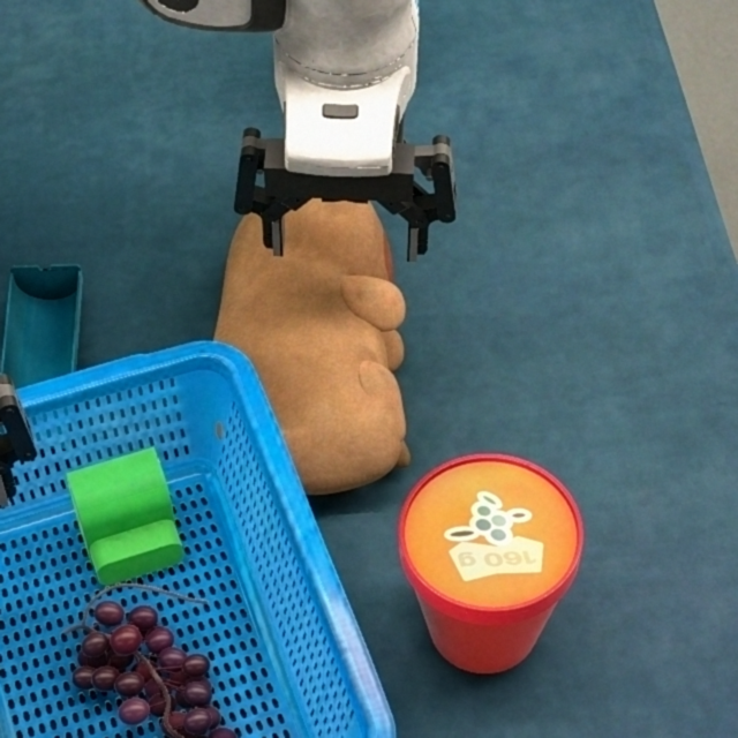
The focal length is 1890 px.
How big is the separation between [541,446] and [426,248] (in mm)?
179

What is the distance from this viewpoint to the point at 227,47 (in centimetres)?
161.4

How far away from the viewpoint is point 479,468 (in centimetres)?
121.3

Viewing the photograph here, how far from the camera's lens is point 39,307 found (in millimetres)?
1444

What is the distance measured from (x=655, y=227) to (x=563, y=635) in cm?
37.4

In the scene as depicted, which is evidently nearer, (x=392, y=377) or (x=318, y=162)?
(x=318, y=162)

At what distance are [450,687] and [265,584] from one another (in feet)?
0.465

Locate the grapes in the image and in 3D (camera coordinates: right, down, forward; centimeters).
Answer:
[93, 647], at (-17.9, 18.1, 122.8)

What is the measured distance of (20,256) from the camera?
1.478 meters

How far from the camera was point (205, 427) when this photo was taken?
52.27 inches

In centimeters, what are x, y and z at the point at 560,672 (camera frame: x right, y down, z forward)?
(12.8, 20.2, 125.8)

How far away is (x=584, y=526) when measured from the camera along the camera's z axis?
1.325 meters

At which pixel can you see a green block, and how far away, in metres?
(142,509), 1.274 metres

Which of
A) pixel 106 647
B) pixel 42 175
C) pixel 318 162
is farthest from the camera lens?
pixel 42 175

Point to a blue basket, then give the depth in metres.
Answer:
[218, 390], 1.302 metres

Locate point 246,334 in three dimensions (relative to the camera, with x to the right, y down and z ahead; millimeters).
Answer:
(-86, -24, 1324)

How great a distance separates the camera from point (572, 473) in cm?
135.2

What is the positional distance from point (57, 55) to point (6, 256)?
22.3 cm

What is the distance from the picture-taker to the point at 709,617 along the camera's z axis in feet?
4.204

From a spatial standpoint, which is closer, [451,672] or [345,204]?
[451,672]
